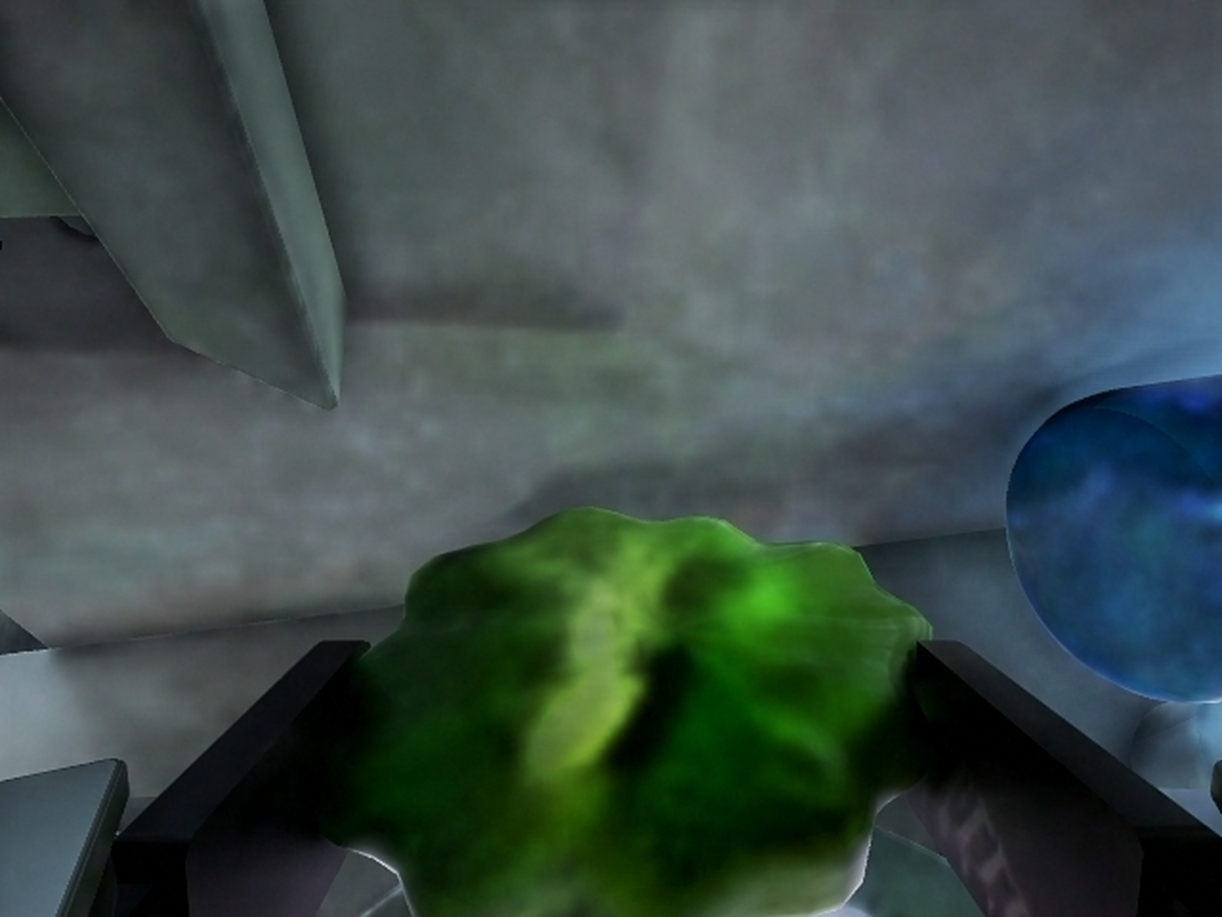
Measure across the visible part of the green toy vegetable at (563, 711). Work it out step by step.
Actual span ≈ 6.2 cm
Endpoints: (353, 711), (922, 711)
Span in pixels = 922 − 353 = 569 px
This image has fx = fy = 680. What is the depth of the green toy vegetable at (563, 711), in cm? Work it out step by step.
Distance from the camera = focal length × actual span ÷ span in pixels = 680 × 6.2 ÷ 569 = 7.4 cm
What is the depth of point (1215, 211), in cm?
9.6
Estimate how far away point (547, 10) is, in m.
0.063
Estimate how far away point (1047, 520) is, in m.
0.121
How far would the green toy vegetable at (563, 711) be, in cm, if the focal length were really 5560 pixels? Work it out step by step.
Distance from the camera = focal length × actual span ÷ span in pixels = 5560 × 6.2 ÷ 569 = 60.6 cm
